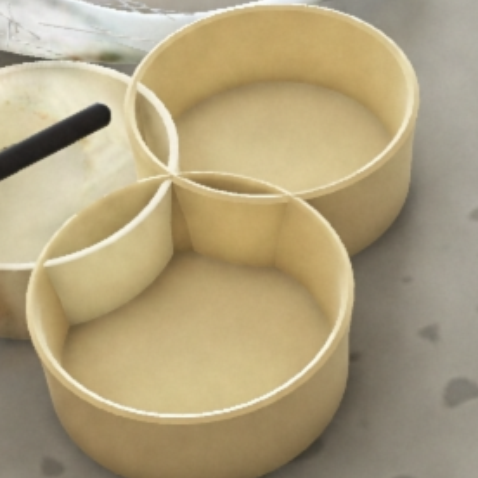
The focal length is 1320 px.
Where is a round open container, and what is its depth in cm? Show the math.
Pixel: (271, 338)
Edges: (29, 330), (349, 330)
Span in the image = 349 − 29 = 320 px
Physical span ≈ 15.5 cm
Depth = focal length × physical span ÷ span in the image = 1320 × 15.5 ÷ 320 = 63.9 cm
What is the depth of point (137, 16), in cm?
82.2
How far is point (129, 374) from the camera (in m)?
0.693
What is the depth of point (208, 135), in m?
0.797
